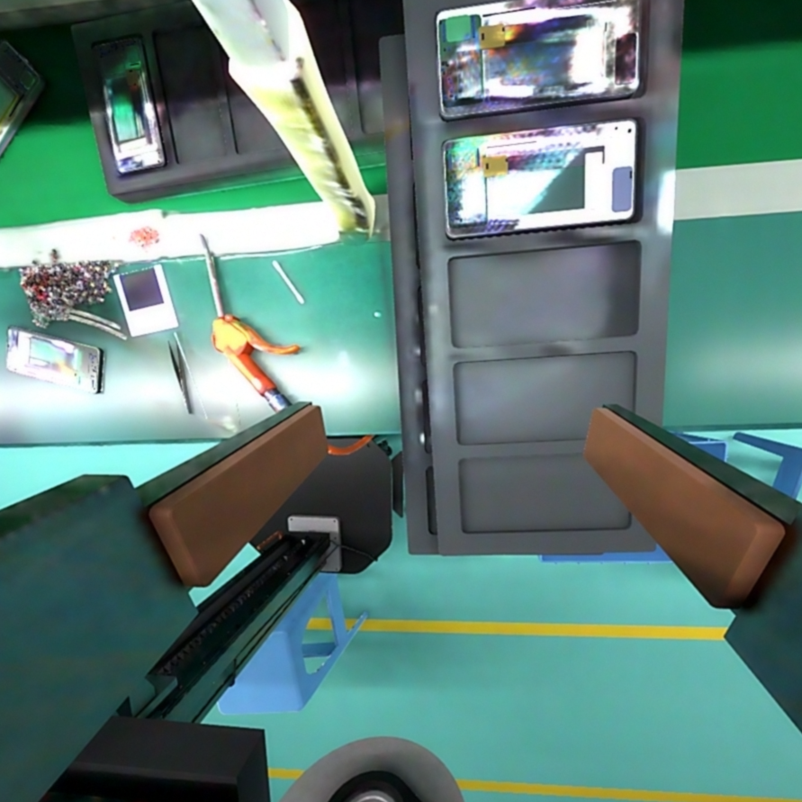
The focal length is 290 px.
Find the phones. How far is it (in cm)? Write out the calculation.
Position in the image: (525, 59)
Edge pixels: (436, 63), (640, 38)
Size in pixels = √((640 - 436)² + (63 - 38)²) = 206 px
True size ≈ 16.7 cm
Depth = focal length · true size / size in pixels = 290 · 16.7 / 206 = 23.5 cm
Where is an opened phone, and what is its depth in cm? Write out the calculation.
Position in the image: (55, 350)
Edge pixels: (48, 381), (60, 337)
Size in pixels = √((60 - 48)² + (381 - 337)²) = 46 px
True size ≈ 8.1 cm
Depth = focal length · true size / size in pixels = 290 · 8.1 / 46 = 51.1 cm
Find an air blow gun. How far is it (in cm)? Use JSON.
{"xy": [245, 340], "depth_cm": 44.5}
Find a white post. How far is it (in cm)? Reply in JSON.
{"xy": [277, 36], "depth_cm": 21.1}
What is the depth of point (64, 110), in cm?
46.0
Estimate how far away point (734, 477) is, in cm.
4.3
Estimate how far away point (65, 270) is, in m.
0.470
